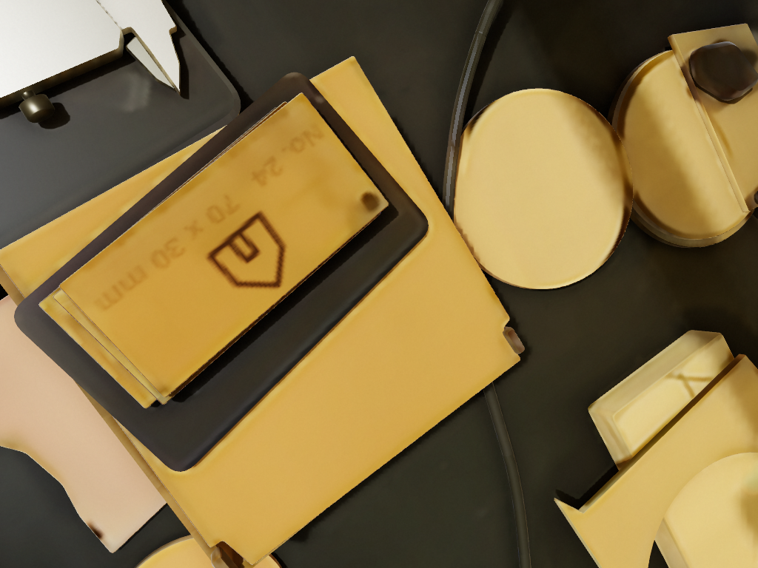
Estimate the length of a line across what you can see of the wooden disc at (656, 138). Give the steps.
Actual span ≈ 6.8 cm
Endpoints: (628, 79), (705, 238)
Apparent span = √((705 − 628)² + (238 − 79)²) = 177 px
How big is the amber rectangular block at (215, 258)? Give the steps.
Actual span ≈ 6.8 cm
Endpoints: (111, 342), (349, 152)
Apparent span = √((349 − 111)² + (342 − 152)²) = 305 px
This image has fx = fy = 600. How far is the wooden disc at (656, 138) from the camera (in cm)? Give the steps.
Depth = focal length × actual span / apparent span = 600 × 6.8 / 177 = 23.1 cm
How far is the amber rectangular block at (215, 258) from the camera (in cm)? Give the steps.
Depth = focal length × actual span / apparent span = 600 × 6.8 / 305 = 13.4 cm
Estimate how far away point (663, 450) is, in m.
0.21
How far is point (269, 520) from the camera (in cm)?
15.1
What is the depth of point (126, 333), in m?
0.13
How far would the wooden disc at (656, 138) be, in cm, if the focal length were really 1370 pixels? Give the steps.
Depth = focal length × actual span / apparent span = 1370 × 6.8 / 177 = 52.6 cm
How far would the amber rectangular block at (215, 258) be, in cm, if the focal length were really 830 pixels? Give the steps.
Depth = focal length × actual span / apparent span = 830 × 6.8 / 305 = 18.5 cm
